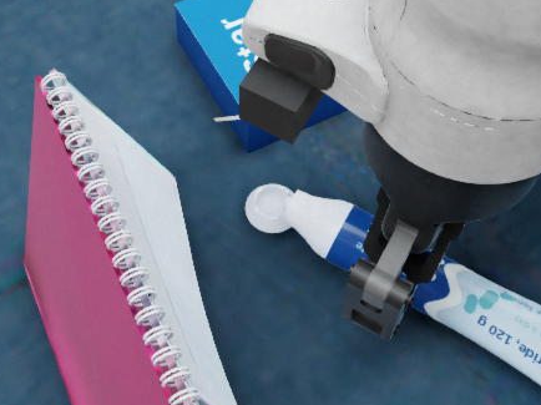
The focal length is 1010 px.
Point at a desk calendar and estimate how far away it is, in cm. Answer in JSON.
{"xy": [122, 358], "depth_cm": 41.5}
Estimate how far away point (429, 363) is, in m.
0.53
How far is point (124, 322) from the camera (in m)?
0.40
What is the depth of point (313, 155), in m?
0.60
